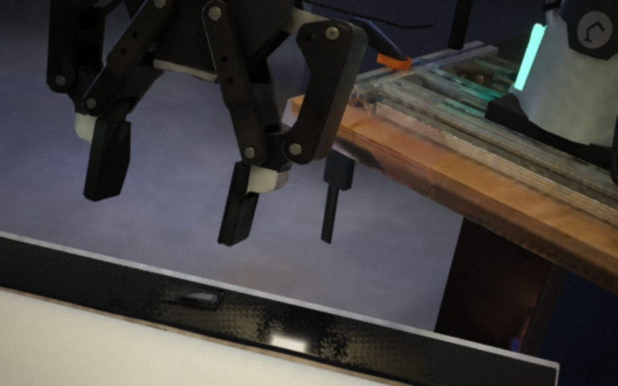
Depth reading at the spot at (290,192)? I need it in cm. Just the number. 214.2
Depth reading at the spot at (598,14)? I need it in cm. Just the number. 67.8
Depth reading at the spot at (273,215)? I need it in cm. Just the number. 202.2
